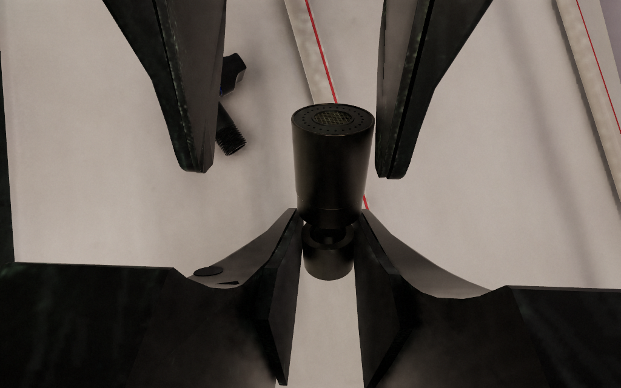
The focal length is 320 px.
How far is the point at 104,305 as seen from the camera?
33mm

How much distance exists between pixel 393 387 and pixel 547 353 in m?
0.069

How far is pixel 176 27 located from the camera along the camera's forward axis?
0.077 meters

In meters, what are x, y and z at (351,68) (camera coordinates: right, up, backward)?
(0.039, 0.120, -0.307)

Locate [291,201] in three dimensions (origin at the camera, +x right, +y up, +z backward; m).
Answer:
(-0.016, -0.006, -0.267)

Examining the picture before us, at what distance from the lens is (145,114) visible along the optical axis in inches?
9.33

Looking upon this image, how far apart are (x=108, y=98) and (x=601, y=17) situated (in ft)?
2.149

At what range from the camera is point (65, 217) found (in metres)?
0.211

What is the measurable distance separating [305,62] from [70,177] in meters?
0.194

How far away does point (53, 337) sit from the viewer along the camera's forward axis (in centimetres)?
3.1

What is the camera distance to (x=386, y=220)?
11.67 inches

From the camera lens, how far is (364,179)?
0.381 feet

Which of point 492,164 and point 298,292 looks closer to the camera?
point 298,292

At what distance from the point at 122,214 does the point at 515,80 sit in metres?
0.440

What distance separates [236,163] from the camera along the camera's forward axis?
0.838 feet

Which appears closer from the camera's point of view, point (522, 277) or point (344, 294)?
point (344, 294)

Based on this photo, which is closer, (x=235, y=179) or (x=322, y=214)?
(x=322, y=214)

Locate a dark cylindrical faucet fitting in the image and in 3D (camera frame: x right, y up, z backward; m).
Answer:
(322, 145), at (0.004, 0.015, -0.101)
